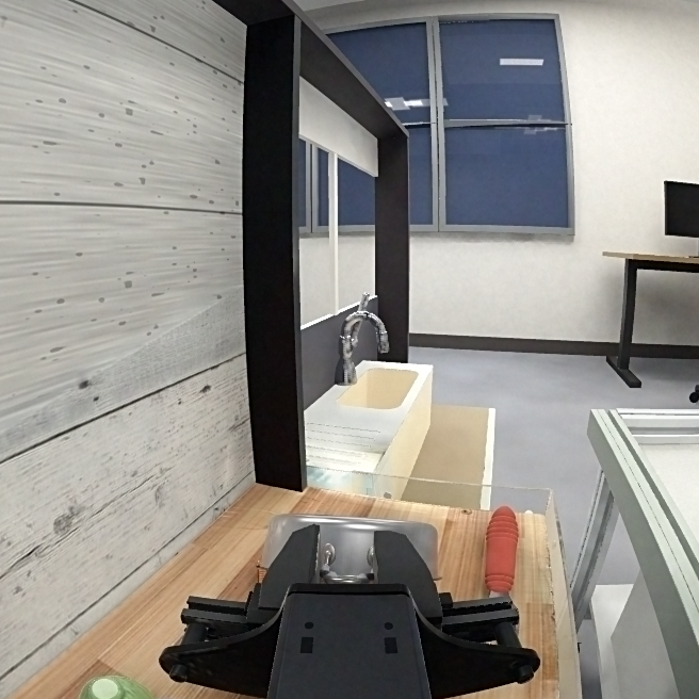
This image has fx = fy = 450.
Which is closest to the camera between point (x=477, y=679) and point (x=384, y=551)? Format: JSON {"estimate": "point (x=477, y=679)"}
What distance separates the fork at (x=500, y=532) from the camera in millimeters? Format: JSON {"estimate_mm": 278}
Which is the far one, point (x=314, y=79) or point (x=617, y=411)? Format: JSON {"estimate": "point (x=617, y=411)"}
